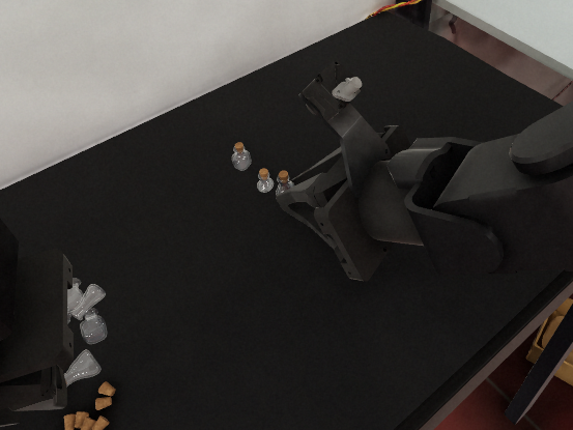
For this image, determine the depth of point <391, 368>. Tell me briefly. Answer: 37.9 centimeters.
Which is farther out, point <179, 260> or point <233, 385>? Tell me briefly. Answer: Point <179, 260> sits farther back.
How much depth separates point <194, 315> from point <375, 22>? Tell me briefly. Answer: Point <375, 22> is 23.5 centimeters farther back.
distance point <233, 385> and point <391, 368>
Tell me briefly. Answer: roughly 11.1 centimeters
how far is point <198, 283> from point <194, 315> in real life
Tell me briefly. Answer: That's roughly 2.8 centimeters.
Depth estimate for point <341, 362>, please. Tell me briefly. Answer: Somewhere near 38.6 centimeters.
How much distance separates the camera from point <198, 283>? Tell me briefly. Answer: It's about 43.8 centimeters away.
